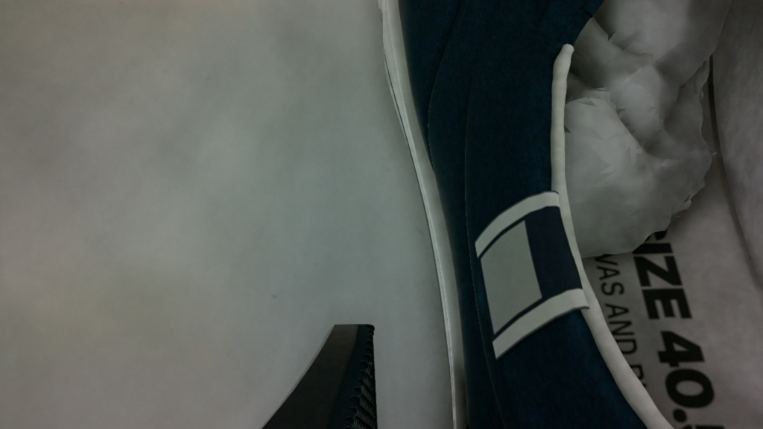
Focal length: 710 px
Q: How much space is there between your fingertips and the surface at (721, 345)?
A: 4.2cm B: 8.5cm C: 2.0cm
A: C: 2.0cm
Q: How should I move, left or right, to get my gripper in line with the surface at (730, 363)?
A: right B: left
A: A: right
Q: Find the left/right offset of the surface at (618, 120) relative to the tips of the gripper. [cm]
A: left: 0.4cm
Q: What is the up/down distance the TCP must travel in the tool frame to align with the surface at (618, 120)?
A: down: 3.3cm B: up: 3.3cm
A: B: up: 3.3cm
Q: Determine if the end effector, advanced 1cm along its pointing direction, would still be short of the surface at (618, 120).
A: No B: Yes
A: B: Yes
